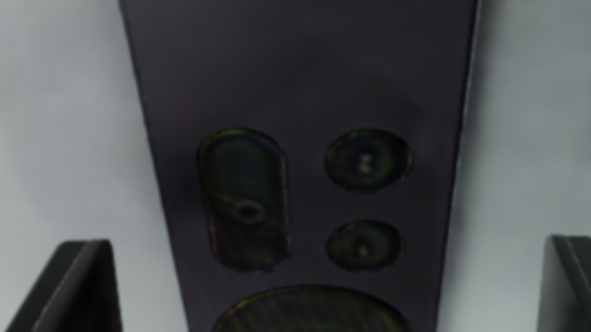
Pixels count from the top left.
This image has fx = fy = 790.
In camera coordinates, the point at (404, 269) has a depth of 5.3 inches.
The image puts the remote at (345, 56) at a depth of 4.1 inches.
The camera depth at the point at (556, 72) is 4.5 inches.
